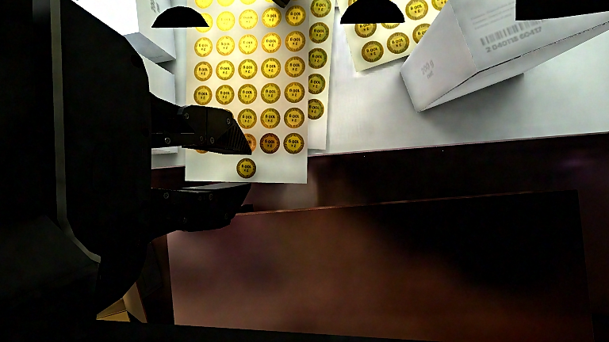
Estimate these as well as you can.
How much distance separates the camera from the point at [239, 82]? Close to 226 mm.
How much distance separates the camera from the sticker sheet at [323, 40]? Close to 216 mm.
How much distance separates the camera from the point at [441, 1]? Close to 204 mm.
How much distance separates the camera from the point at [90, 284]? Close to 16 mm.
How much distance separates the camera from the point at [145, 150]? Close to 72 mm.
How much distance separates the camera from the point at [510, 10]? Close to 121 mm.
